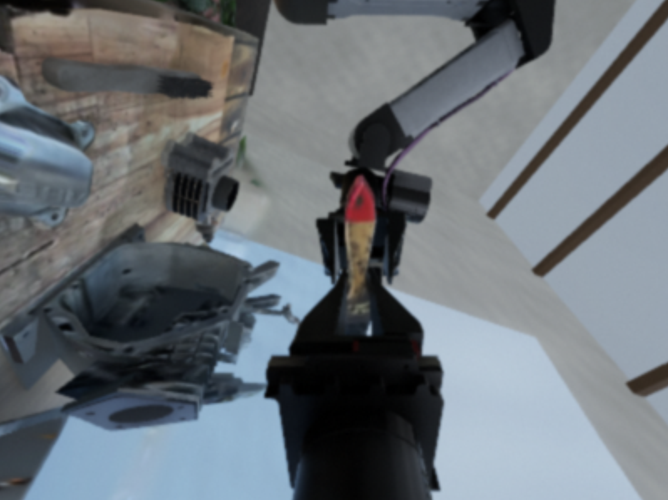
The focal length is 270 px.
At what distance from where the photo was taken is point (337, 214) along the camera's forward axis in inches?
12.16

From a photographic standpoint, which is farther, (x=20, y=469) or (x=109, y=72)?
(x=20, y=469)

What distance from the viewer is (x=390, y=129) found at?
342 millimetres

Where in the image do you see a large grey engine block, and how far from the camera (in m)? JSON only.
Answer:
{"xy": [161, 296], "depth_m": 0.432}

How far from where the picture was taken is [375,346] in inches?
4.93

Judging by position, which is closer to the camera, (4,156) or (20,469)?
(4,156)

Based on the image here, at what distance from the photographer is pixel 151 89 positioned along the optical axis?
0.321 meters

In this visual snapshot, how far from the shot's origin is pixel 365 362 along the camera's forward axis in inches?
4.61

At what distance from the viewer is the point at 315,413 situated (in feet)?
0.404

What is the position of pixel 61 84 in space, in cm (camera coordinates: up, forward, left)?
(12.4, 22.4, 20.3)

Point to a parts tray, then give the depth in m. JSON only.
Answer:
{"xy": [20, 460], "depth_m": 0.305}

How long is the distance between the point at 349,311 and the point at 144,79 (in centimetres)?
32.4

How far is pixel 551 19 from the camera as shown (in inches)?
11.81

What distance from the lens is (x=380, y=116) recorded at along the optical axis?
0.337 meters

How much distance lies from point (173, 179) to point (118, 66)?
0.610 ft

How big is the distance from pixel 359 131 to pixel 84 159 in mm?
271

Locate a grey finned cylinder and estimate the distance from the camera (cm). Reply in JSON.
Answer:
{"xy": [190, 173], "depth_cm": 42.1}

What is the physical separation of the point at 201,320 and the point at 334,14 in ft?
1.349

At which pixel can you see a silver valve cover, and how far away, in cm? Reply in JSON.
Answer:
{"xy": [37, 154], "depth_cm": 20.8}

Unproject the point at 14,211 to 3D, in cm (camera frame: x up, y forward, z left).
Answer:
(2.9, 23.4, 24.6)

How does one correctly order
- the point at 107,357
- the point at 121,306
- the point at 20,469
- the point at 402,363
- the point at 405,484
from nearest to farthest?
1. the point at 405,484
2. the point at 402,363
3. the point at 107,357
4. the point at 20,469
5. the point at 121,306
